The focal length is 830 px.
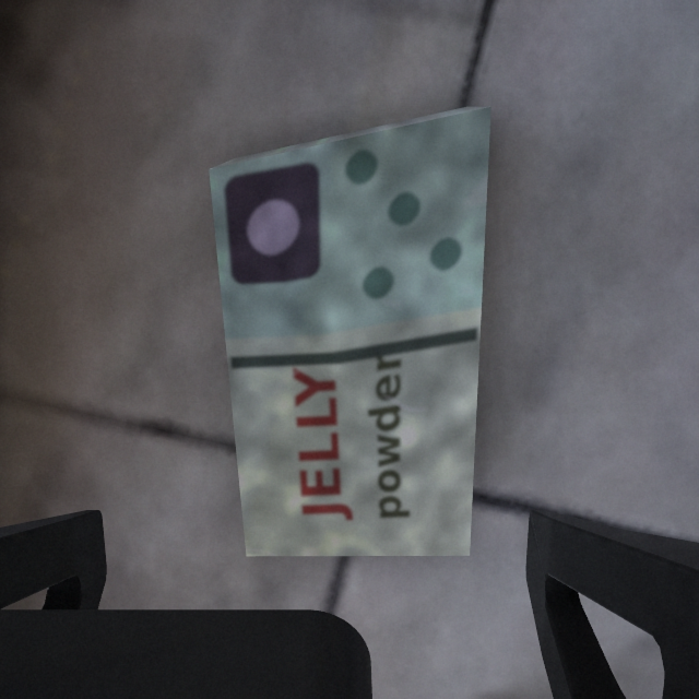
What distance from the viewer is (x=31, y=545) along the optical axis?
0.404ft

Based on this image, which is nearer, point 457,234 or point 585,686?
point 585,686

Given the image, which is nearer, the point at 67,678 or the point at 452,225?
the point at 67,678

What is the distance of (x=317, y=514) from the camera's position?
21.6cm

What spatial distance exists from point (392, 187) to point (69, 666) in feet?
0.463

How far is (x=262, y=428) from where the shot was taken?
0.209 metres

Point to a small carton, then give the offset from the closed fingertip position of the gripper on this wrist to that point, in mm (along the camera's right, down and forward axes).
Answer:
(400, 232), offset (18, -64, 38)

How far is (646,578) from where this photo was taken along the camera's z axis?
10.0cm

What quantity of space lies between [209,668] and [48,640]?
0.051 ft

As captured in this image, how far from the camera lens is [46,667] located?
7.2 centimetres

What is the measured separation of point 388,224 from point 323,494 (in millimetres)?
71

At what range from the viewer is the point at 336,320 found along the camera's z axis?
201 mm

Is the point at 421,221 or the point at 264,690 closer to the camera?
the point at 264,690

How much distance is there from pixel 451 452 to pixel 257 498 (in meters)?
0.051

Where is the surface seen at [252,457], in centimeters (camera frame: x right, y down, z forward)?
(-2.5, 2.7, 21.1)

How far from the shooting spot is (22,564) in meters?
0.120

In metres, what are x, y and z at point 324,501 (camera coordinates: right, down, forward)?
(-0.006, 0.039, 0.215)

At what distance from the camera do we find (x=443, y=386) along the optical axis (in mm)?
206
